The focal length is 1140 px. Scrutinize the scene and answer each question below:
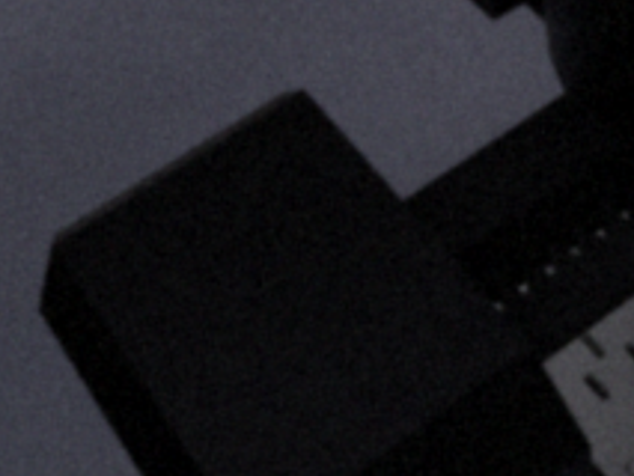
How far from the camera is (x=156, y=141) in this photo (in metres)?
0.371

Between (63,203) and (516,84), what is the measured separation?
0.143 m

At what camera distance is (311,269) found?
123 mm

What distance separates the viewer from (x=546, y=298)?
12.9 centimetres

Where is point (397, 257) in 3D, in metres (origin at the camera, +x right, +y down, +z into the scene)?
(0.009, 0.002, 0.122)

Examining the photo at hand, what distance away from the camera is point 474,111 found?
0.347 m

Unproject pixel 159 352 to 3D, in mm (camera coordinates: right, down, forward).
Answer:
(-16, 12, 122)

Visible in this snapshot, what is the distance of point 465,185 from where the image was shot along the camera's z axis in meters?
0.131

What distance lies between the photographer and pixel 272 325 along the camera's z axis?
0.396 ft

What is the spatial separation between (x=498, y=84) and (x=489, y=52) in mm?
14

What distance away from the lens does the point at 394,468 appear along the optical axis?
11.1 cm

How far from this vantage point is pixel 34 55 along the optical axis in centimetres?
40.7

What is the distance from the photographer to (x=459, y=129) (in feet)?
1.130

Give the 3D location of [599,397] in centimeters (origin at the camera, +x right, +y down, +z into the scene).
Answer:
(6.5, 3.7, 25.7)

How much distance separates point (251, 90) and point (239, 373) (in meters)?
0.263
